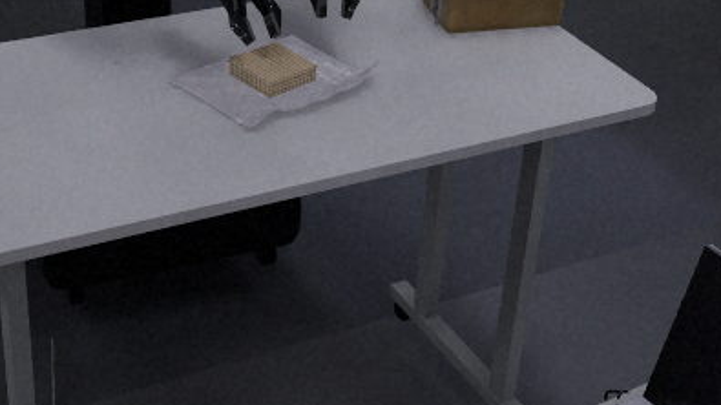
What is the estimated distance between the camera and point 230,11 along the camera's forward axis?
220.2cm

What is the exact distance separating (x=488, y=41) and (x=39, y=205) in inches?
35.53

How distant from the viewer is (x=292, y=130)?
2129 mm

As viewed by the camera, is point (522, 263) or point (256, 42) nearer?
point (256, 42)

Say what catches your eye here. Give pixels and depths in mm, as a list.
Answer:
- clear bubble wrap [230,92]: 2212 mm

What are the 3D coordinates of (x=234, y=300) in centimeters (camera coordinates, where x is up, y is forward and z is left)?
(-21.7, 308.9, 28.1)

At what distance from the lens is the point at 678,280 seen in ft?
10.745

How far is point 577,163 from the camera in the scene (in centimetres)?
371.9

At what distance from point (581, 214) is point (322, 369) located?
0.928m

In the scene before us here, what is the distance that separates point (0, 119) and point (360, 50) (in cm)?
62.8

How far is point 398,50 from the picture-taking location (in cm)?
238.8

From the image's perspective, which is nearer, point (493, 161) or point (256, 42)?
point (256, 42)

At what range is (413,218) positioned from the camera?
11.255ft

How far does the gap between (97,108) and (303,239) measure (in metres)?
1.222

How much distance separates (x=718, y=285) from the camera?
168.9 cm

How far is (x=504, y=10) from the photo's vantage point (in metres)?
2.460

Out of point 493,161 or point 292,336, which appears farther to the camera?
point 493,161

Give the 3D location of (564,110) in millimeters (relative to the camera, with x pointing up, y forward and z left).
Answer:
(149, 2242, -331)
